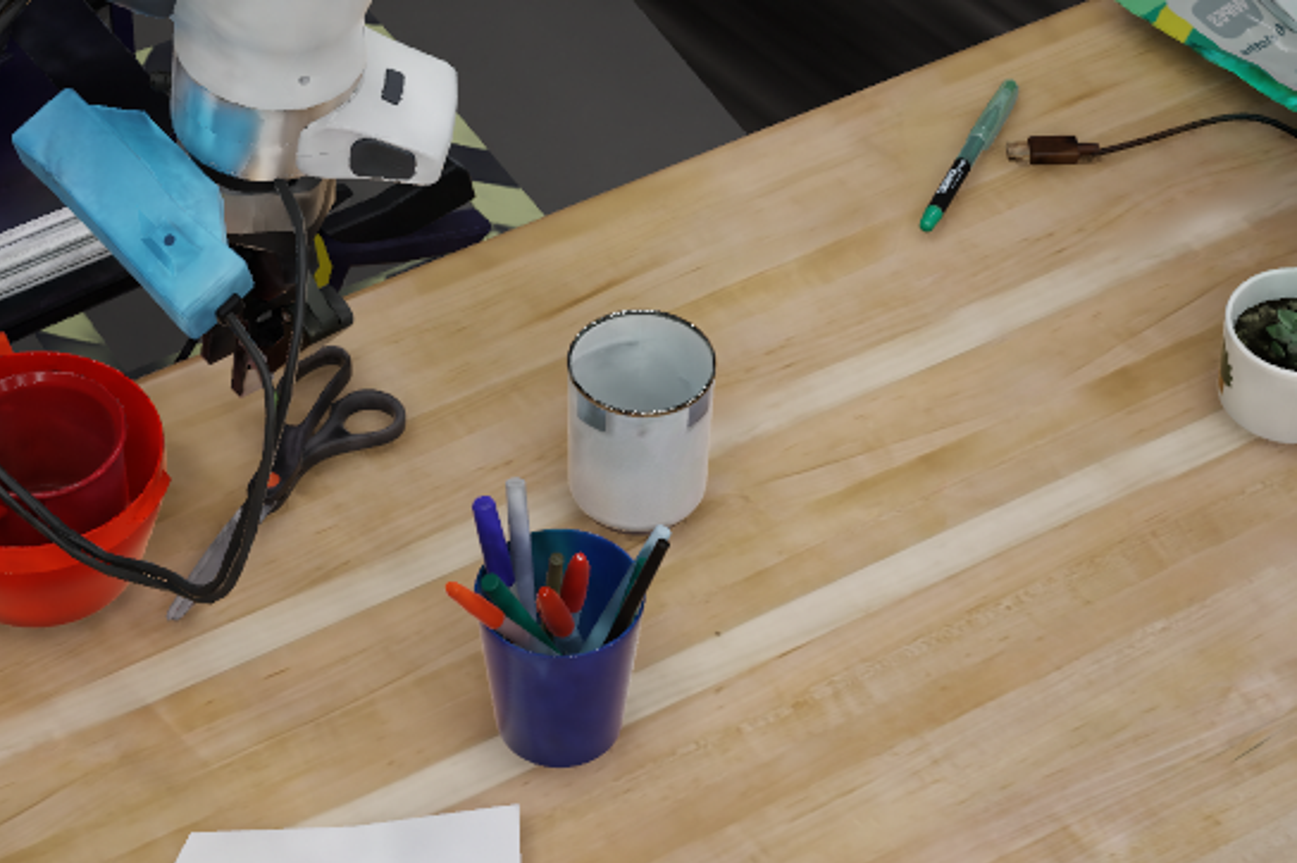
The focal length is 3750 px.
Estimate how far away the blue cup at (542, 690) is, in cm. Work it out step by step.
Actual size ≈ 6.9 cm
Endpoints: (491, 698), (631, 678)
Size in pixels = √((631 - 491)² + (698 - 678)²) = 141 px
Distance = focal length × actual size / size in pixels = 3750 × 6.9 / 141 = 183.5 cm
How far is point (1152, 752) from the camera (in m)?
1.829
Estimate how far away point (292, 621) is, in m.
1.888
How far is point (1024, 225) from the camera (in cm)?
208.5
